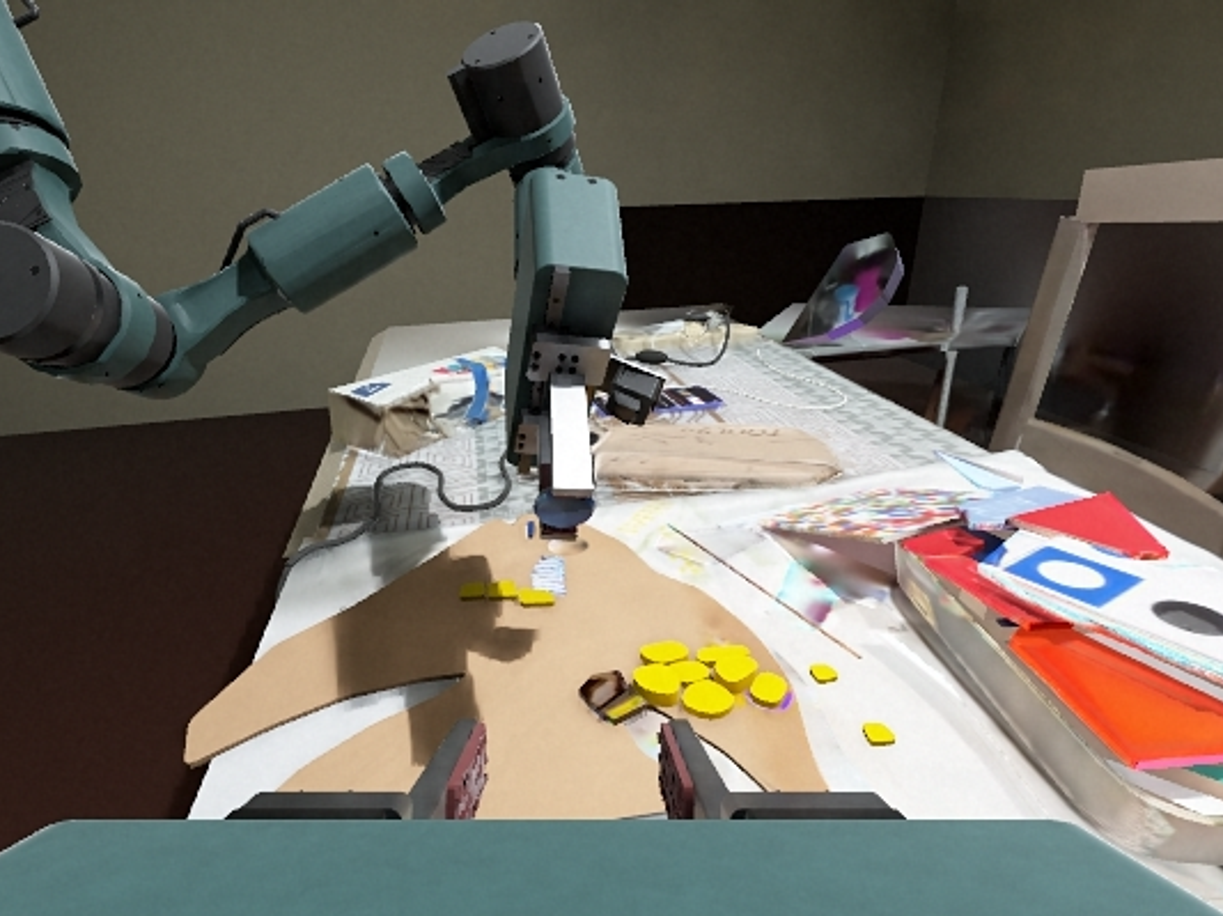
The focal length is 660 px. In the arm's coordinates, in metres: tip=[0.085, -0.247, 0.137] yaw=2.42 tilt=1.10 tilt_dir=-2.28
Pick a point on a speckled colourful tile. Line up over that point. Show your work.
Speckled colourful tile: at (866, 519)
Spot straight below the gripper: below the picture
Offset right in the picture ≈ 0.216 m
Offset up in the picture ≈ 0.314 m
Picture right, in the arm's axes = (cos(yaw), sin(yaw)) = (cos(2.42), sin(2.42)) = (-0.751, 0.661)
Picture up, in the arm's axes = (-sin(yaw), cos(yaw)) = (-0.661, -0.751)
Move = offset right · picture right + offset up · picture up = 0.216 · (-0.751, 0.661) + 0.314 · (-0.661, -0.751) = (-0.370, -0.093) m
New position = tip + move = (0.085, -0.247) + (-0.370, -0.093) = (-0.285, -0.340) m
Length of the move = √((-0.370)² + (-0.093)²) = 0.382 m
Lined up already (within 0.02 m)? 0.382 ≥ 0.02, so no
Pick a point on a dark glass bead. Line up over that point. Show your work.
Dark glass bead: at (572, 508)
Spot straight below the gripper: below the picture
Offset right in the picture ≈ -0.002 m
Offset up in the picture ≈ 0.138 m
Picture right, in the arm's axes = (cos(yaw), sin(yaw)) = (cos(2.42), sin(2.42)) = (-0.751, 0.661)
Picture up, in the arm's axes = (-sin(yaw), cos(yaw)) = (-0.661, -0.751)
Move = offset right · picture right + offset up · picture up = -0.002 · (-0.751, 0.661) + 0.138 · (-0.661, -0.751) = (-0.090, -0.105) m
New position = tip + move = (0.085, -0.247) + (-0.090, -0.105) = (-0.005, -0.352) m
Length of the move = √((-0.090)² + (-0.105)²) = 0.138 m
Lined up already (within 0.02 m)? 0.138 ≥ 0.02, so no
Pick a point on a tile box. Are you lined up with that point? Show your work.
Tile box: at (996, 678)
Spot straight below the gripper: below the picture
Offset right in the picture ≈ 0.231 m
Offset up in the picture ≈ 0.162 m
Picture right, in the arm's axes = (cos(yaw), sin(yaw)) = (cos(2.42), sin(2.42)) = (-0.751, 0.661)
Picture up, in the arm's axes = (-sin(yaw), cos(yaw)) = (-0.661, -0.751)
Move = offset right · picture right + offset up · picture up = 0.231 · (-0.751, 0.661) + 0.162 · (-0.661, -0.751) = (-0.281, 0.031) m
New position = tip + move = (0.085, -0.247) + (-0.281, 0.031) = (-0.196, -0.216) m
Length of the move = √((-0.281)² + 0.031²) = 0.283 m
Lined up (within 0.02 m)? 0.283 ≥ 0.02, so no
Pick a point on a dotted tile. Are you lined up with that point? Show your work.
Dotted tile: at (1068, 568)
Spot straight below the gripper: below the picture
Offset right in the picture ≈ 0.276 m
Offset up in the picture ≈ 0.191 m
Picture right, in the arm's axes = (cos(yaw), sin(yaw)) = (cos(2.42), sin(2.42)) = (-0.751, 0.661)
Picture up, in the arm's axes = (-sin(yaw), cos(yaw)) = (-0.661, -0.751)
Move = offset right · picture right + offset up · picture up = 0.276 · (-0.751, 0.661) + 0.191 · (-0.661, -0.751) = (-0.334, 0.039) m
New position = tip + move = (0.085, -0.247) + (-0.334, 0.039) = (-0.249, -0.208) m
Length of the move = √((-0.334)² + 0.039²) = 0.336 m
Lined up (within 0.02 m)? 0.336 ≥ 0.02, so no
